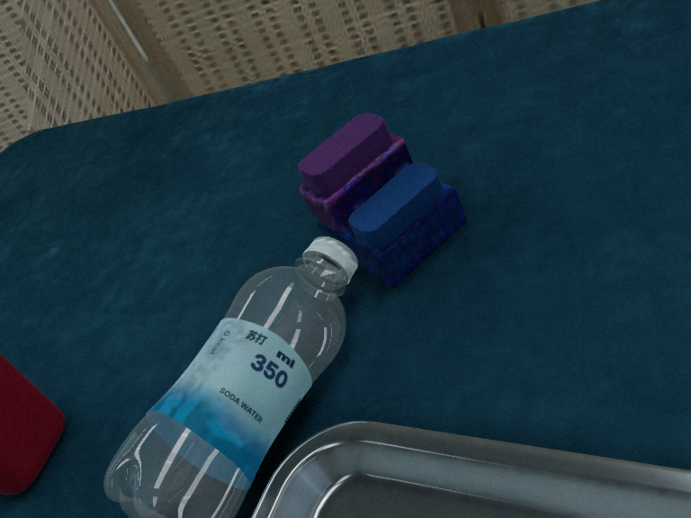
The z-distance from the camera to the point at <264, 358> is 13 inches.
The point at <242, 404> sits 12 inches from the camera.
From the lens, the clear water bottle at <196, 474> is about 12 inches away.
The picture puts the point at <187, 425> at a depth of 12 inches.
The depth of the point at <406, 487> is 12 inches.
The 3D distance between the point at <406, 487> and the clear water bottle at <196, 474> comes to 4 inches.
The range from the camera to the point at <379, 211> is 15 inches.
